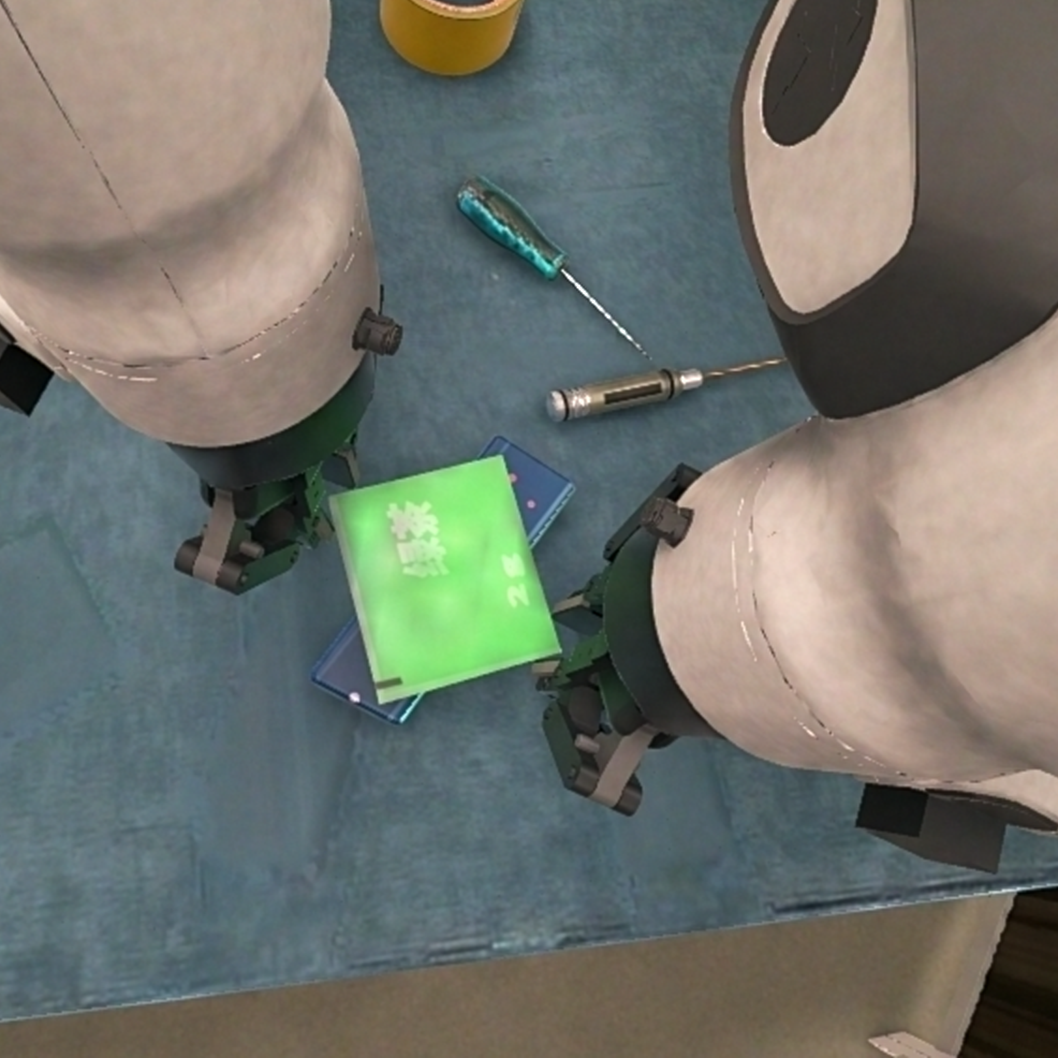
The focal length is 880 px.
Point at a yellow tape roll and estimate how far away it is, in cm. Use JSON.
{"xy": [485, 38], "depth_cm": 54.7}
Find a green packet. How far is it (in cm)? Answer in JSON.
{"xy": [431, 530], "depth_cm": 40.8}
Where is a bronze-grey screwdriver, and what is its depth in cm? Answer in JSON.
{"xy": [560, 399], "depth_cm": 50.3}
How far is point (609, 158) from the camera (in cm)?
56.8
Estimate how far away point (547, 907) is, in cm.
45.0
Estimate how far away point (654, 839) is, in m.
0.462
